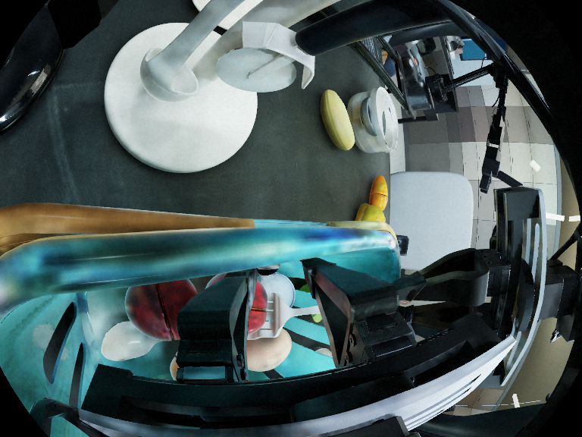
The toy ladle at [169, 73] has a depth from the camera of 7.9cm.
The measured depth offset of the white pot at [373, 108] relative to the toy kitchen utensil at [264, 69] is 21.4cm.
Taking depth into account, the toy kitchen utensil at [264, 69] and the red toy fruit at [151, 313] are 13.7cm apart.
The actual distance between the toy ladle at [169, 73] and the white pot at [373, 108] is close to 30.0cm.
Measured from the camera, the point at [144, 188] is 13.9cm away.
